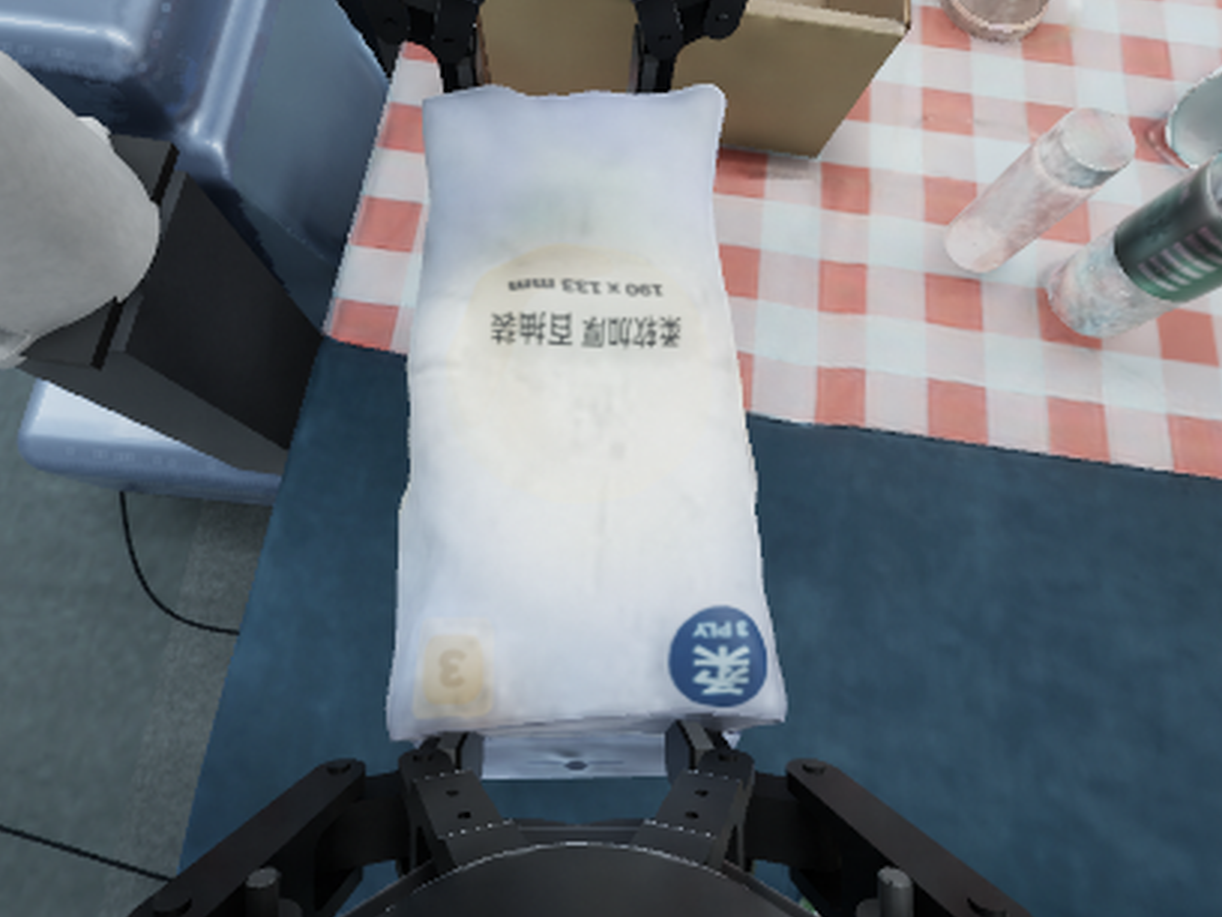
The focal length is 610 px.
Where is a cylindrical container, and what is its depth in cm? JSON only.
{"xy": [1001, 223], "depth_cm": 38.7}
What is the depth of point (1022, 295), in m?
0.429
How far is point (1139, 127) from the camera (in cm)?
46.9
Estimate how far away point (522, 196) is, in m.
0.192
